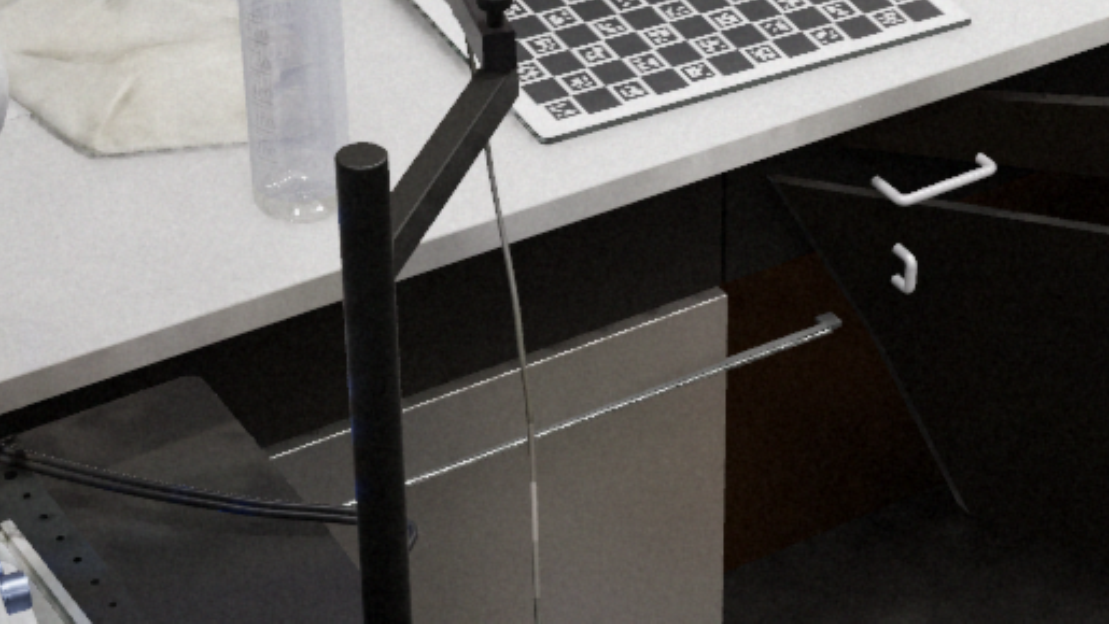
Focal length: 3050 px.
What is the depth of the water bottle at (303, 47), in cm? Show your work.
Physical span ≈ 7.2 cm
Edges: (241, 52), (344, 45)
Span in the image = sqrt((344 - 241)^2 + (52 - 45)^2) = 103 px
Distance from the camera = focal length * physical span / span in the image = 3050 * 7.2 / 103 = 213.2 cm
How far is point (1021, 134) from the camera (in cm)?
254.0
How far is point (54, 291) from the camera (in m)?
2.149
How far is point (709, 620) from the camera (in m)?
2.599
